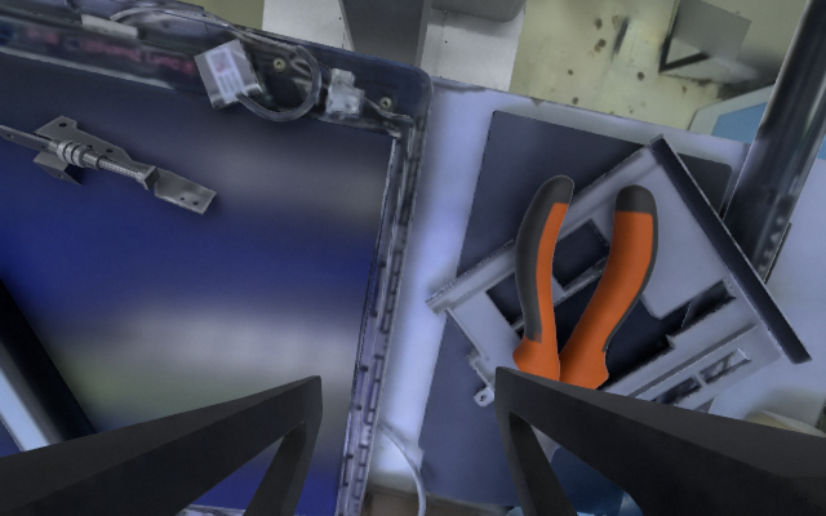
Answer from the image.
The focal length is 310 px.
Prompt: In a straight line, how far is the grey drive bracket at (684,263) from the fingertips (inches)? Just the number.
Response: 6.0

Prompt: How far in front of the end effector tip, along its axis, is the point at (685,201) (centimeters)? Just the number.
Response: 5.9

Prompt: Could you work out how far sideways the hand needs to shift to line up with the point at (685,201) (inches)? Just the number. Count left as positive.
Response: -5.2

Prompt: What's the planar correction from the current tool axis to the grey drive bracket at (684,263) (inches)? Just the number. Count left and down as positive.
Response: (-5.4, -1.2)

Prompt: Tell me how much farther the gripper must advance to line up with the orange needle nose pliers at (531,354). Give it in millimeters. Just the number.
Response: 46

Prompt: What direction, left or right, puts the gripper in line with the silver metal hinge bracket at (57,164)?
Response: left

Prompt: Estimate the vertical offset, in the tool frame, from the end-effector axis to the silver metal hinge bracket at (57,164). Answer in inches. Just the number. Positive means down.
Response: -3.0

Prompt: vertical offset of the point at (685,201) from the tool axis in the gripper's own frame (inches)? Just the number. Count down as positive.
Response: -2.4

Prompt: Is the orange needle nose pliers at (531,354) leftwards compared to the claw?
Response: Nope

